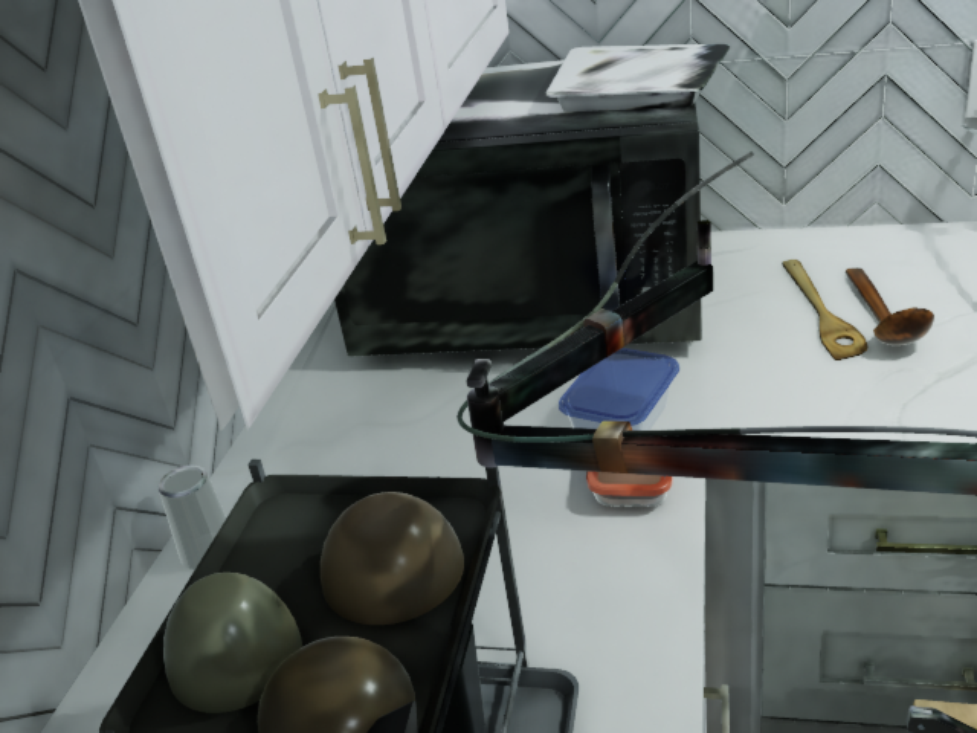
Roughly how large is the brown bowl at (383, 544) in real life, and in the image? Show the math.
True span ≈ 10.8 cm
Edges: (320, 558), (463, 558)
Span in pixels = 463 − 320 = 143 px
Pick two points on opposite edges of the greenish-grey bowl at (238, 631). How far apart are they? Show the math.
True span ≈ 9.6 cm
Edges: (178, 700), (268, 586)
Span in pixels = √((268 − 178)² + (700 − 586)²) = 145 px
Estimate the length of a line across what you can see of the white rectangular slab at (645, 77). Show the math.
True span ≈ 22.0 cm
Edges: (552, 79), (712, 76)
Span in pixels = √((712 − 552)² + (79 − 76)²) = 160 px
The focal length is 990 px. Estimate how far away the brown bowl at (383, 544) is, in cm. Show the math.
Distance = focal length × true span ÷ span in pixels = 990 × 10.8 ÷ 143 = 74.8 cm
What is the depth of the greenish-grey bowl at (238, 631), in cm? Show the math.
Distance = focal length × true span ÷ span in pixels = 990 × 9.6 ÷ 145 = 65.5 cm
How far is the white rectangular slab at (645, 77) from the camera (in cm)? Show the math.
Distance = focal length × true span ÷ span in pixels = 990 × 22.0 ÷ 160 = 136.1 cm
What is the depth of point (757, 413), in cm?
128.0
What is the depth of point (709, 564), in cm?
137.9
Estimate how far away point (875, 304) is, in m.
1.446
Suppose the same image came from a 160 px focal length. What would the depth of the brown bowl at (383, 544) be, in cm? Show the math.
Distance = focal length × true span ÷ span in pixels = 160 × 10.8 ÷ 143 = 12.1 cm
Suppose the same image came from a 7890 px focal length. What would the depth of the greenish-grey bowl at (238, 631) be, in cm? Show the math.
Distance = focal length × true span ÷ span in pixels = 7890 × 9.6 ÷ 145 = 522.4 cm
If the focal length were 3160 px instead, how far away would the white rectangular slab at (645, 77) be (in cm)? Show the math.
Distance = focal length × true span ÷ span in pixels = 3160 × 22.0 ÷ 160 = 434.5 cm
